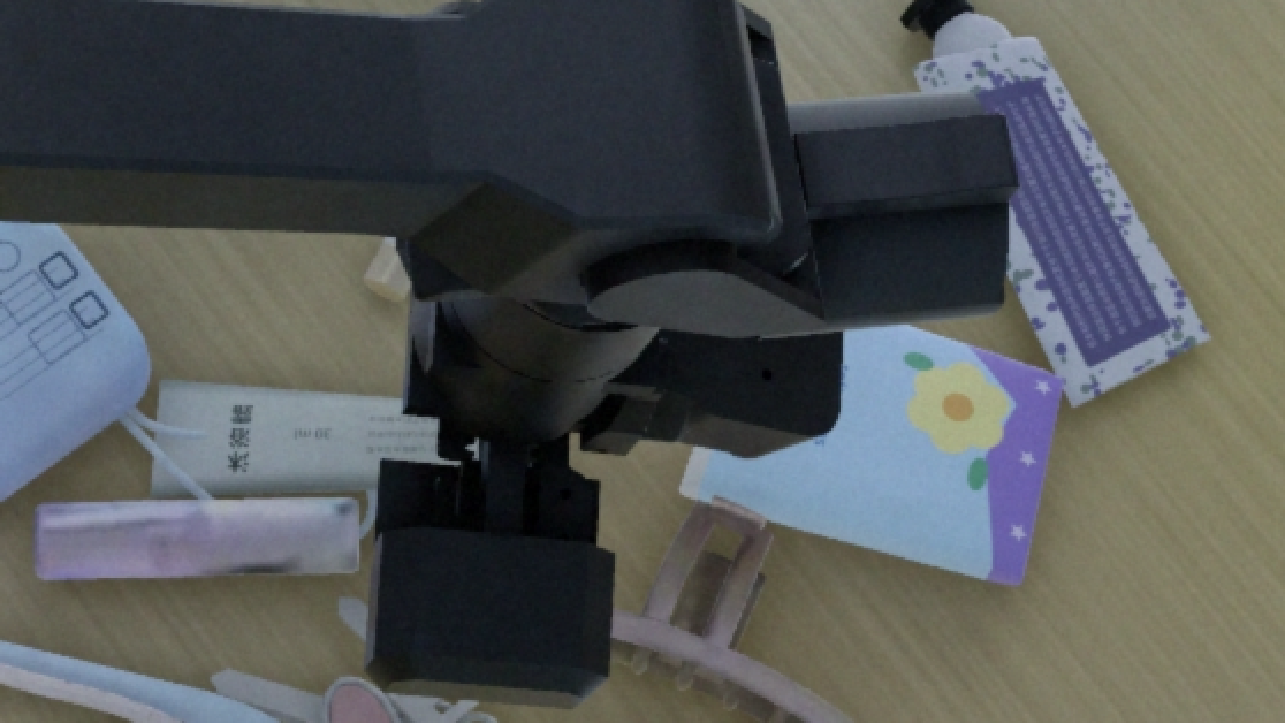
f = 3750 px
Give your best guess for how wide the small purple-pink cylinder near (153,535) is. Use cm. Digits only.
2.2

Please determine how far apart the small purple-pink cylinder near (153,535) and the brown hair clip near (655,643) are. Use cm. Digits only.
14.7

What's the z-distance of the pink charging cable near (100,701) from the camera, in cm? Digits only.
106.2

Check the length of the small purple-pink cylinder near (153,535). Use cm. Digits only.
5.9

